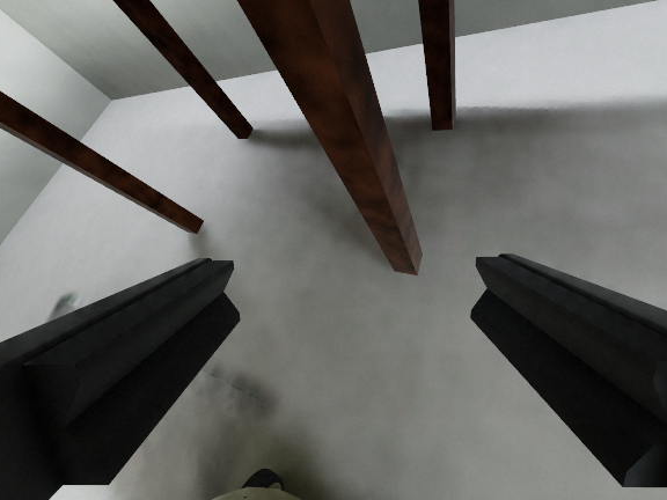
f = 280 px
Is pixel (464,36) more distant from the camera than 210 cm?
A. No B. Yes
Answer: A
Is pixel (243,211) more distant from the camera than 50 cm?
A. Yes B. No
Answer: A
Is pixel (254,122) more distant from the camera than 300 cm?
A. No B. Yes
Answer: A
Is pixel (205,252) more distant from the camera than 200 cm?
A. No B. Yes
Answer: A
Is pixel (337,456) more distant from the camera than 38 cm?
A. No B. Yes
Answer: B
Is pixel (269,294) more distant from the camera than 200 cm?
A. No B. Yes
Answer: A
